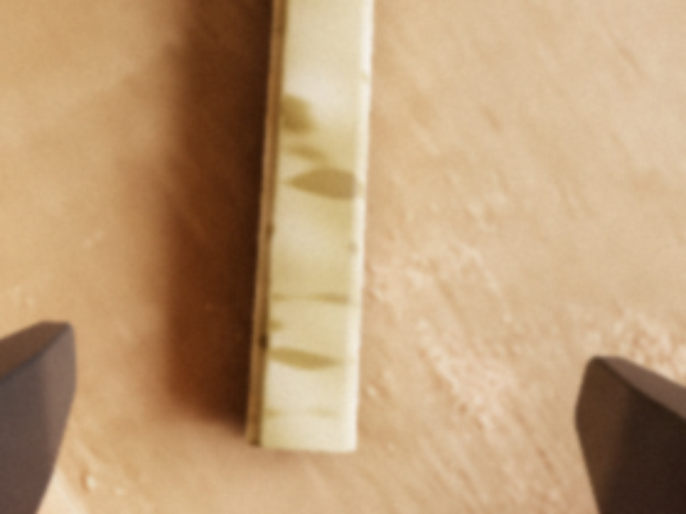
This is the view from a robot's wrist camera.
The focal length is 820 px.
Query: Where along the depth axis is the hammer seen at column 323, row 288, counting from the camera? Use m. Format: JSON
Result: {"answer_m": 0.185}
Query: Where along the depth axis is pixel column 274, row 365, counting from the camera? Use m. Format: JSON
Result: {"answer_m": 0.182}
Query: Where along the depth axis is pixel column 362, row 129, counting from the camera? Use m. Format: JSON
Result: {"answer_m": 0.192}
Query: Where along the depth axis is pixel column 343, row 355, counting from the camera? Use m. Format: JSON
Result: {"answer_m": 0.184}
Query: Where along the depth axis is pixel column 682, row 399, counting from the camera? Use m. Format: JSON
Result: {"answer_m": 0.095}
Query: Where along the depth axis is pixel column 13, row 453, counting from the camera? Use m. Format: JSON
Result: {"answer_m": 0.086}
